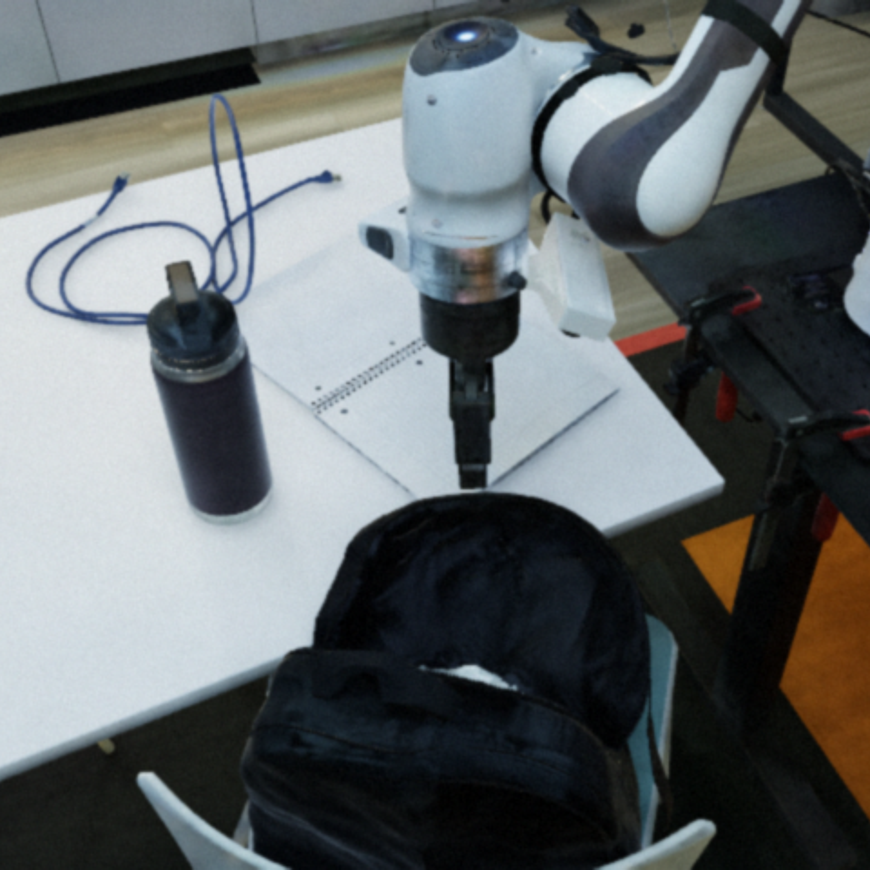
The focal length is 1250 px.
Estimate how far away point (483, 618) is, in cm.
113.2
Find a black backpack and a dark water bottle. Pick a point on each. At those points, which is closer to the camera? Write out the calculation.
Black backpack: at (437, 760), depth ≈ 86.5 cm
Dark water bottle: at (227, 399), depth ≈ 110.6 cm
Depths: 86.5 < 110.6
Closer to the camera: black backpack
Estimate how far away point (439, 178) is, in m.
0.81
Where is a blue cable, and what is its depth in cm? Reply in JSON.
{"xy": [122, 176], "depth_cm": 157.5}
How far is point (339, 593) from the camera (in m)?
1.13
